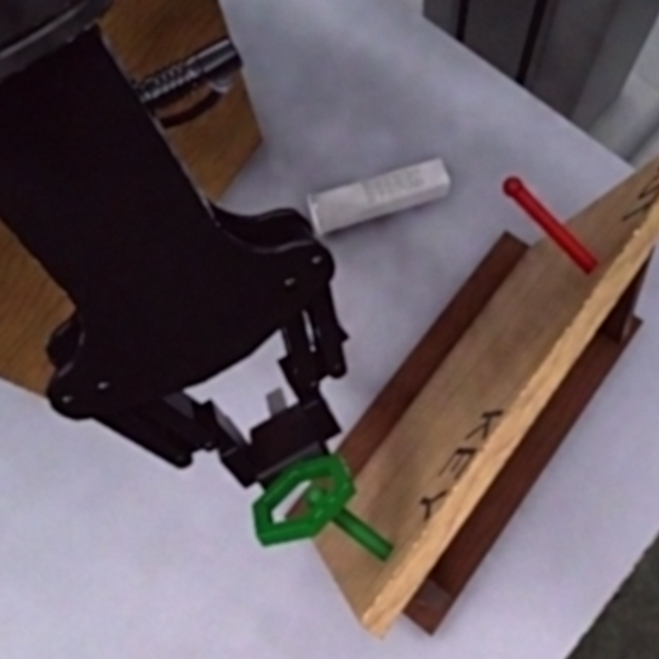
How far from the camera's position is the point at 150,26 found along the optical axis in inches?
12.59

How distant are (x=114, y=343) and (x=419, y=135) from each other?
32.1 centimetres

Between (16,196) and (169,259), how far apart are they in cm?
3.8

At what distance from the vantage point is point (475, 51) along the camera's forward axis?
2.212 feet

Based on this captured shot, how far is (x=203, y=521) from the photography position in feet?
1.307

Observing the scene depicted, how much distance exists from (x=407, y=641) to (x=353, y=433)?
11.4cm

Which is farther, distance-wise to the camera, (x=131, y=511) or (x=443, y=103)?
(x=443, y=103)

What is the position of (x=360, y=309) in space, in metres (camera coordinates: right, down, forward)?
(0.020, -0.013, 0.429)

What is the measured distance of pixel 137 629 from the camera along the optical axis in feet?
1.261

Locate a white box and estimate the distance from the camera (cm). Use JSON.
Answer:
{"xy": [431, 179], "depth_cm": 43.0}

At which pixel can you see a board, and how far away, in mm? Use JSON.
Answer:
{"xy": [486, 443], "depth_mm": 212}

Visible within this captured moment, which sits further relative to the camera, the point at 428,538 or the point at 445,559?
the point at 445,559

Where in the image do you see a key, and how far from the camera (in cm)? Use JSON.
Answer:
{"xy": [305, 453], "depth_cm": 23.7}

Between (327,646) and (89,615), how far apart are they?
0.425 feet

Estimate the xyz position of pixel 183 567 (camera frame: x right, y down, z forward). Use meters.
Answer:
(-0.079, 0.131, 0.392)

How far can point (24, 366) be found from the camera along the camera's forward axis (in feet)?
1.212

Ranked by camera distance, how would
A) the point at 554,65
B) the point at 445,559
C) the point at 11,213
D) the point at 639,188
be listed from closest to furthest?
the point at 11,213, the point at 639,188, the point at 445,559, the point at 554,65

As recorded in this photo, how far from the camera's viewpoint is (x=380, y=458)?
359 mm

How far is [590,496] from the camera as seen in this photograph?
38.2 centimetres

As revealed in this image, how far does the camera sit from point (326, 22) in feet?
1.630
